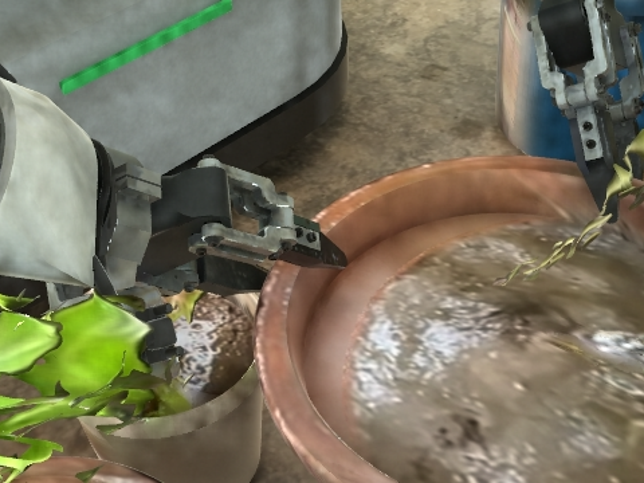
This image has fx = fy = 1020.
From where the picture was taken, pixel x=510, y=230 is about 60.0 centimetres away.
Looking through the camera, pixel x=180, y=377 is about 64.1 centimetres away.
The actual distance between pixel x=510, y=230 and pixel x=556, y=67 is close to 9.8 centimetres.
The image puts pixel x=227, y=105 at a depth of 84.7 centimetres.
